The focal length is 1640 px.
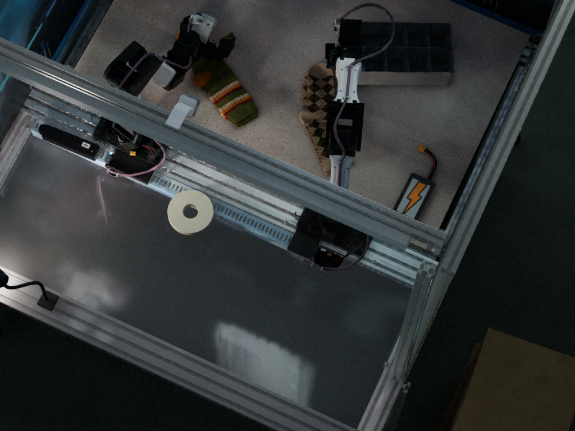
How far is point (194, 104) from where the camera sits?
135.99 inches

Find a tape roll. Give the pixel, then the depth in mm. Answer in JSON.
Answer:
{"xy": [205, 220], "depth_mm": 4378}

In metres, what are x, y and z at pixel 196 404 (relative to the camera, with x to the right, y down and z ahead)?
(-0.279, 0.577, 5.011)

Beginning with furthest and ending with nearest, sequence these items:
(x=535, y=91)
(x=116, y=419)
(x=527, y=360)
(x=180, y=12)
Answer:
(x=116, y=419)
(x=180, y=12)
(x=527, y=360)
(x=535, y=91)

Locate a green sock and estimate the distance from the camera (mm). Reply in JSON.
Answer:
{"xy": [223, 89], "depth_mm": 4515}

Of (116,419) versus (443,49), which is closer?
(443,49)

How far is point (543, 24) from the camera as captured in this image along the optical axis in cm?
456.0

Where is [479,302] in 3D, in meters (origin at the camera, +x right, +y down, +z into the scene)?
(0.598, 0.271, 5.121)

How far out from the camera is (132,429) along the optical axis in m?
4.984

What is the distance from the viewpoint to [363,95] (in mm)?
4522

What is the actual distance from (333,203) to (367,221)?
0.081m

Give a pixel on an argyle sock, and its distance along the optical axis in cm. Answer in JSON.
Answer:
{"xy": [305, 97], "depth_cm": 451.2}

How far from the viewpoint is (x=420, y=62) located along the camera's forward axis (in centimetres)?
454.2

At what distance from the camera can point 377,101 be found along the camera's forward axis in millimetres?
4517

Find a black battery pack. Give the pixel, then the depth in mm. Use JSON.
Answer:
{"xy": [412, 198], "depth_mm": 4396}

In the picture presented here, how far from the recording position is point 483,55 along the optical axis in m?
4.564

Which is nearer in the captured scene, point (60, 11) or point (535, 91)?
point (535, 91)

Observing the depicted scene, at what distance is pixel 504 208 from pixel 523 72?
2.357 feet

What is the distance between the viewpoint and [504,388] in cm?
426.5

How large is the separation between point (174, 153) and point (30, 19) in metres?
0.536

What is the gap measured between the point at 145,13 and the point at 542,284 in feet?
5.022
